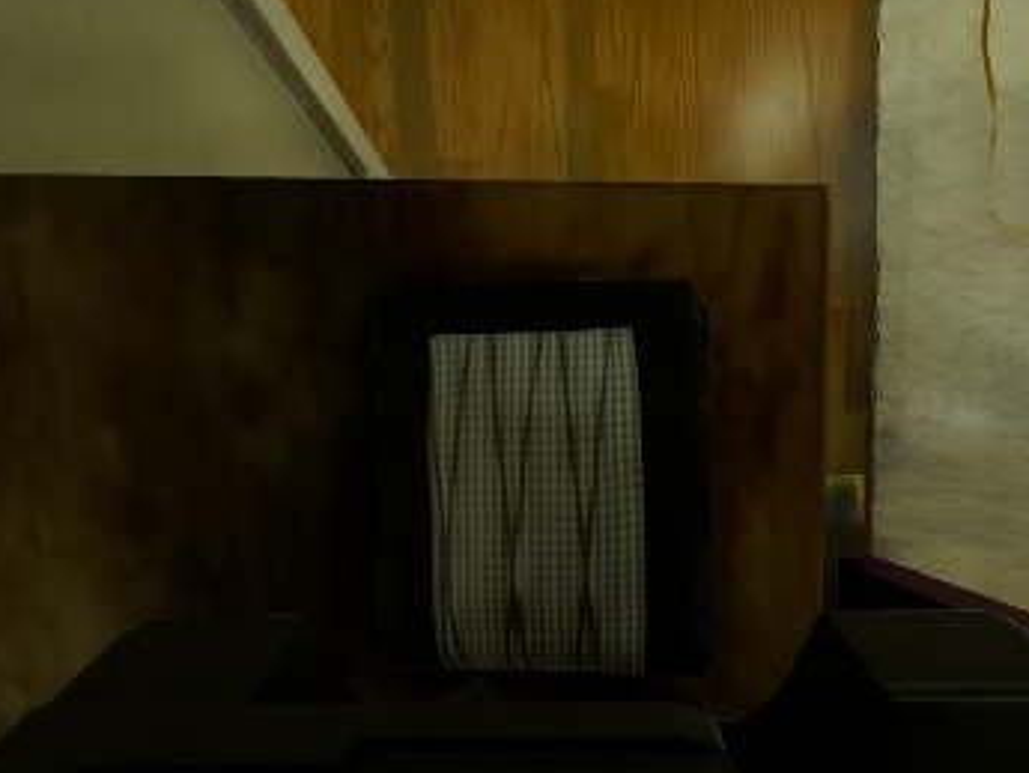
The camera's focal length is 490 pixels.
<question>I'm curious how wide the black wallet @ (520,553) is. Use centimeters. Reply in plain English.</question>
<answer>To grasp the black wallet @ (520,553), the gripper must open about 8.6cm.</answer>
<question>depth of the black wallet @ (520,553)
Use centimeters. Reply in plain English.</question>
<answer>The black wallet @ (520,553) is at a depth of 12.6cm.</answer>
